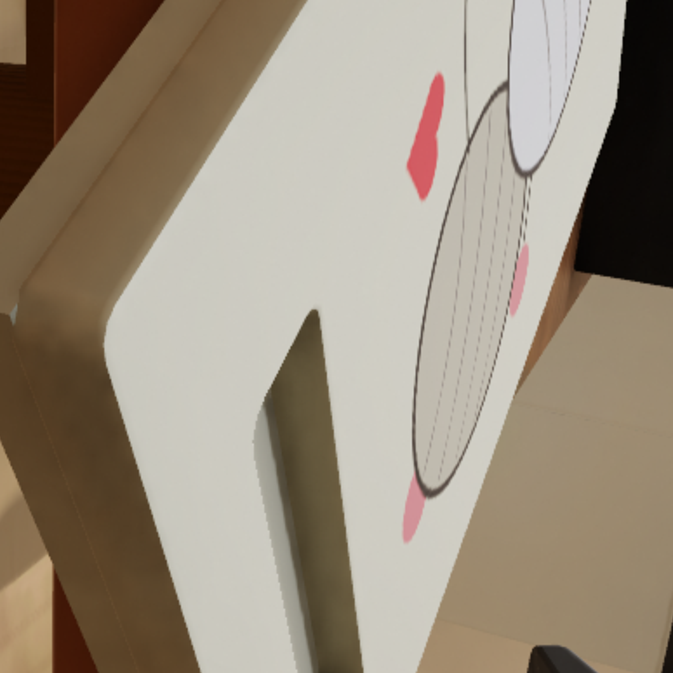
From the camera's viewpoint, the farther of the cream door panel seen at (x=268, y=326) and the spot at pixel (x=63, y=251) is the cream door panel seen at (x=268, y=326).
Measured point to point, the spot at pixel (x=237, y=399) and the spot at pixel (x=188, y=573) are 2.0 cm apart.
The spot at pixel (x=630, y=167) is farther from the camera than the spot at pixel (x=289, y=162) by 35.6 cm.
